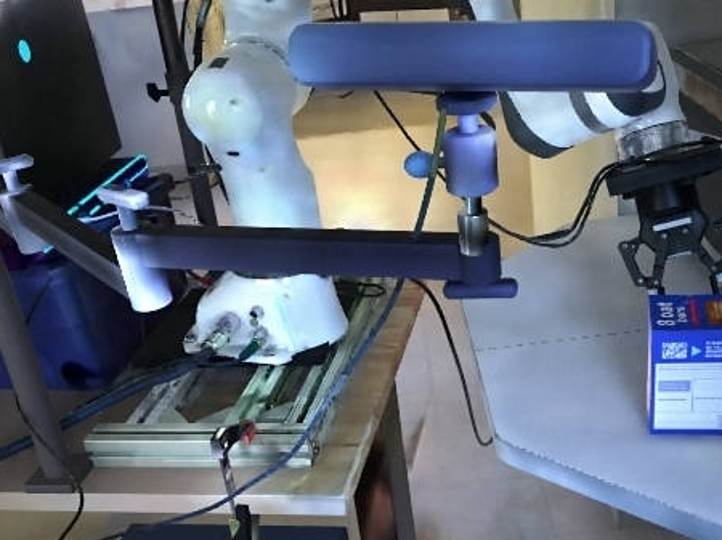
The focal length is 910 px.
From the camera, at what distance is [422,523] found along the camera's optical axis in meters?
2.050

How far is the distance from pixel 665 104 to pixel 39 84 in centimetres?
80.4

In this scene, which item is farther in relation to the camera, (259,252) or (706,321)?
(706,321)

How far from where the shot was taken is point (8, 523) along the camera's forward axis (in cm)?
229.9

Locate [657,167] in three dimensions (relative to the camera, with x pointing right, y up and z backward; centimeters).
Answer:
(33.2, 11.6, -100.9)

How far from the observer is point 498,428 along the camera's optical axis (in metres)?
1.072

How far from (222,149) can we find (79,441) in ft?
1.358

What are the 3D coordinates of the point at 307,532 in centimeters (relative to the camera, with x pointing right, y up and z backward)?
(-10.1, -49.6, -170.7)

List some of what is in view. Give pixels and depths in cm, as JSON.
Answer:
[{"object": "thick cord", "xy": [146, 383], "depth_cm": 115.2}, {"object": "blue snack box", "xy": [685, 402], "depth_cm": 98.9}]

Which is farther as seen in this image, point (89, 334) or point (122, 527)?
point (122, 527)

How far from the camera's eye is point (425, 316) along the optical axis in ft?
10.004

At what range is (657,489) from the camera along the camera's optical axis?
36.41 inches

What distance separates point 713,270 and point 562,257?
0.461 metres

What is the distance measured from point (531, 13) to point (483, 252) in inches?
83.43

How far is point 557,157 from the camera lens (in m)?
2.272

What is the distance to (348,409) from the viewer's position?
3.766 feet

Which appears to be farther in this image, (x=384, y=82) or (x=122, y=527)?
(x=122, y=527)

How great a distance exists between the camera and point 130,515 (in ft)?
7.386
